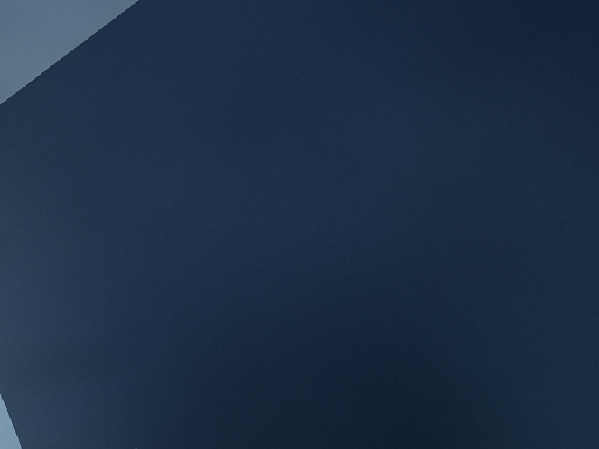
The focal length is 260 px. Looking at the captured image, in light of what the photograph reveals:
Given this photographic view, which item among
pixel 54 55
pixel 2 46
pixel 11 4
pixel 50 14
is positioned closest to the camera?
pixel 11 4

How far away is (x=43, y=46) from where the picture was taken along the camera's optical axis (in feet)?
5.161

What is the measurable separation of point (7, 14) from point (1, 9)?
0.030 metres

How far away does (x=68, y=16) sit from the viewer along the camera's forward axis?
1436mm

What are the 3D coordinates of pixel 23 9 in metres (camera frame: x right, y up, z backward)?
(-1.439, 1.121, -1.333)

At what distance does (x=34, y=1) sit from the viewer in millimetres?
1308

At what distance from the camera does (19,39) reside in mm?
1484

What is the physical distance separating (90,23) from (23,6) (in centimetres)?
27.7

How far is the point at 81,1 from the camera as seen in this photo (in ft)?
4.508

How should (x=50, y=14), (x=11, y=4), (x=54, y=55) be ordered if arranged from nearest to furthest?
(x=11, y=4), (x=50, y=14), (x=54, y=55)

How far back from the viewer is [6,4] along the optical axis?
1.282 metres

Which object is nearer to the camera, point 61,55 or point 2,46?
point 2,46

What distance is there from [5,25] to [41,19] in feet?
0.594

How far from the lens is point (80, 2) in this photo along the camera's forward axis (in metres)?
1.378

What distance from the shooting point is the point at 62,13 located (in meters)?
1.408

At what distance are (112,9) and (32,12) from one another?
380 millimetres

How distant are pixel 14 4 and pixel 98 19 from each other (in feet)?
1.140

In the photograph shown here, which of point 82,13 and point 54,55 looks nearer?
point 82,13

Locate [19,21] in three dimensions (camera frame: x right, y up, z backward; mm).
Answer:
(-1521, 1102, -1385)

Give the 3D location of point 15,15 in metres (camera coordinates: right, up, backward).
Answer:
(-1.501, 1.105, -1.350)

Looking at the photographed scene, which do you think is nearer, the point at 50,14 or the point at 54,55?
the point at 50,14

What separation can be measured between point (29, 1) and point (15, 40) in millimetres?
336

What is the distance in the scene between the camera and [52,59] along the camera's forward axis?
1.683m
